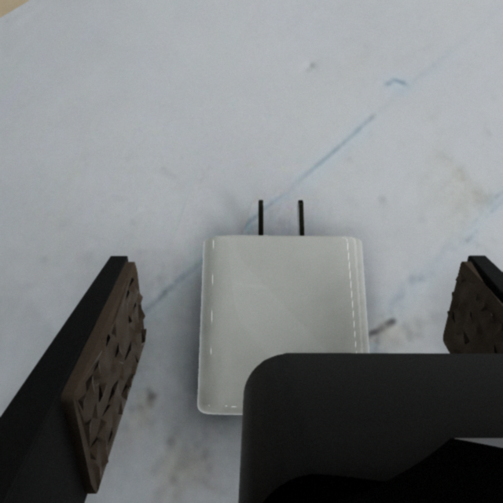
* **pixel (48,54) depth:** 185 mm
* **pixel (313,185) forward distance from tips along the gripper's axis:** 60 mm
* **move to pixel (48,38) in tool frame:** left: 93 mm; up: 55 mm; forward: 106 mm
* **fingertip centering move for pixel (48,54):** left: 92 mm; up: 50 mm
